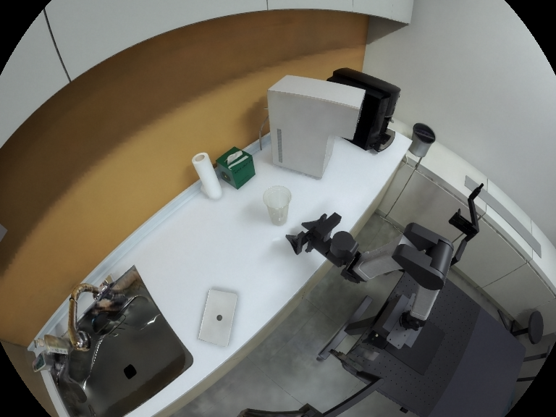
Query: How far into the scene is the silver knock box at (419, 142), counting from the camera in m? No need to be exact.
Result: 1.11
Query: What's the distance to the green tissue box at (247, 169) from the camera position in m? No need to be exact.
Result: 0.88
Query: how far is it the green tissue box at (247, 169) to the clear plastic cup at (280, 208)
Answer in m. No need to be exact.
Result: 0.29
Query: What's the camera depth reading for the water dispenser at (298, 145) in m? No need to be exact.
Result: 0.81
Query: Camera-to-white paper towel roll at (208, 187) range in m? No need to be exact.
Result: 0.81
